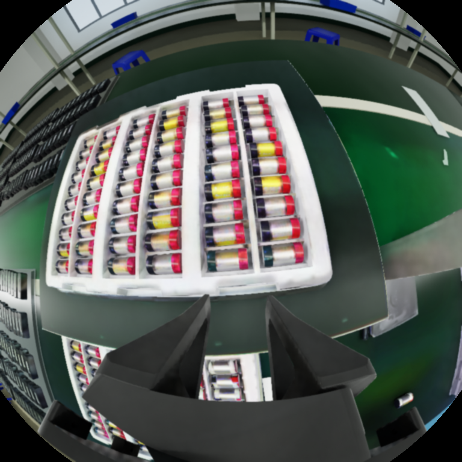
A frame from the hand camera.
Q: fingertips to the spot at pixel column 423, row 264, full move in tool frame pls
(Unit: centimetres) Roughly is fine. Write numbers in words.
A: eighteen centimetres to the right; one centimetre up; one centimetre forward
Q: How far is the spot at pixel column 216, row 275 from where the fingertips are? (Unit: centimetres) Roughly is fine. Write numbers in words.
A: five centimetres
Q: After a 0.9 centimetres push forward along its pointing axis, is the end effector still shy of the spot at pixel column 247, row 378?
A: yes
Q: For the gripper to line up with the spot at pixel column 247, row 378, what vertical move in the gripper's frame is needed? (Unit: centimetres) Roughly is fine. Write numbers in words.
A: fifteen centimetres down
